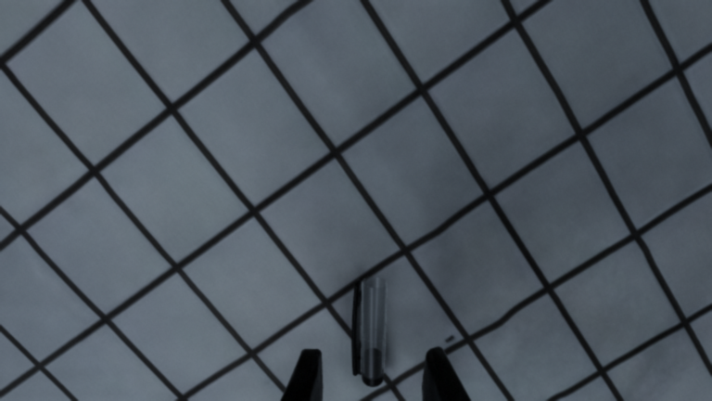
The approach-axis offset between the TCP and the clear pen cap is 14 mm.
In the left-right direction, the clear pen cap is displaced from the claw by 1 mm right.
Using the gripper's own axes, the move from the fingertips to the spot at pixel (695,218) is 126 mm right, 39 mm up and 34 mm forward.
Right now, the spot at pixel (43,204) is 138 mm from the gripper tips.
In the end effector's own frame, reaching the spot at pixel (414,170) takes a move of 16 mm right, 58 mm up and 38 mm forward.
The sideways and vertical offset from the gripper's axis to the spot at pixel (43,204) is 126 mm left and 44 mm up.
